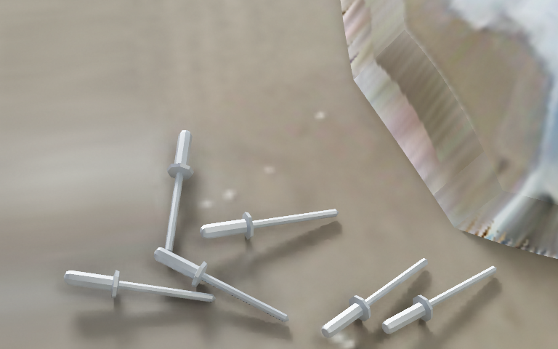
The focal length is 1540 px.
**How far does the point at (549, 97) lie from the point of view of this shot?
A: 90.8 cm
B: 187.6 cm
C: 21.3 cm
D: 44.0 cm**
D

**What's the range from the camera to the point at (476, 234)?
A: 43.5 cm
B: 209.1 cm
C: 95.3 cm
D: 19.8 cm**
A

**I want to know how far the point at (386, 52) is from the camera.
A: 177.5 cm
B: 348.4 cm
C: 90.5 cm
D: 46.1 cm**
D

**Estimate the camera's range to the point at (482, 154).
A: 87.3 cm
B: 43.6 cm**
B

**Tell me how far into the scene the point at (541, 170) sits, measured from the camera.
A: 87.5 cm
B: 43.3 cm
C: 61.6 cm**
B

